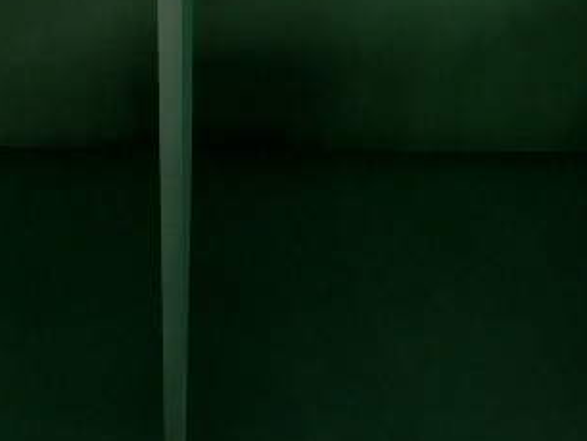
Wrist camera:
Query: So is the spot at (41, 66) further from the camera than 90 mm, would you say? True or false?
Result: True.
Query: Is the spot at (202, 190) in excess of 400 mm from the lens? True or false?
Result: False.
Query: What distance is the spot at (290, 14) from the camera at, in millimeters?
Result: Approximately 155 mm.
Query: I want to know how far the spot at (56, 336) is from the camera. In millimeters, please.
Result: Approximately 135 mm.
Query: Work out how far the spot at (432, 35) is from the camera's viewpoint. In millimeters, please.
Result: Approximately 158 mm.
Query: camera to the spot at (41, 292) distance pls
In millimeters, please.
Result: Approximately 141 mm.
